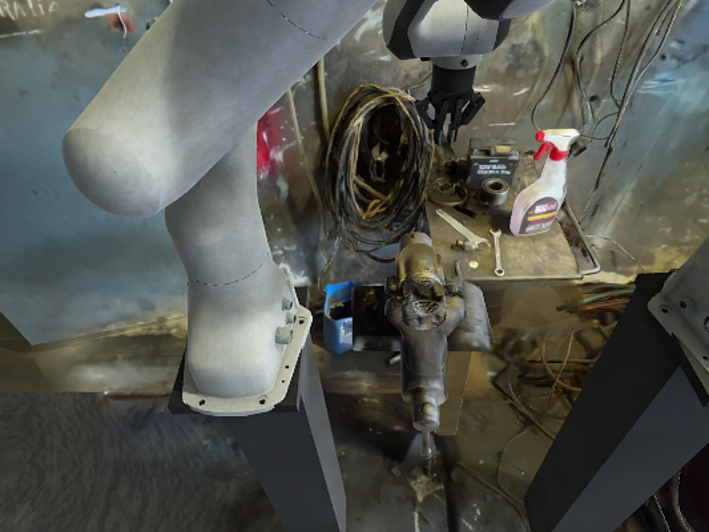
farther item, the point at (321, 5) vs the wheel bearing at (494, 196): The wheel bearing at (494, 196)
range to the point at (327, 443): 103 cm
Distance (the spray bottle at (544, 204), the point at (218, 289)): 74 cm
depth excess of the spray bottle at (544, 204) over the point at (653, 310): 35 cm
depth at the point at (700, 438): 80 cm
